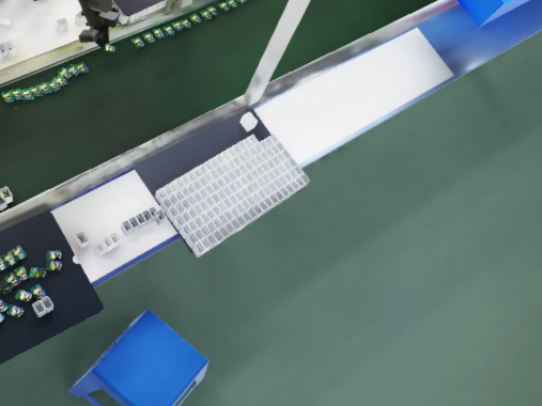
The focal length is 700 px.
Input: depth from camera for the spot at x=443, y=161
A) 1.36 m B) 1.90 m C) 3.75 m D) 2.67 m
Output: C)
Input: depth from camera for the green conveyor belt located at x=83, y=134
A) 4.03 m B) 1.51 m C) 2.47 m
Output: C)
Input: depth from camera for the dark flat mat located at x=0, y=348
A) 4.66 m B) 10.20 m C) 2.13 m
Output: C)
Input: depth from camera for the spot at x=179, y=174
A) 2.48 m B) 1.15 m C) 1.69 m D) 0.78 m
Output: A)
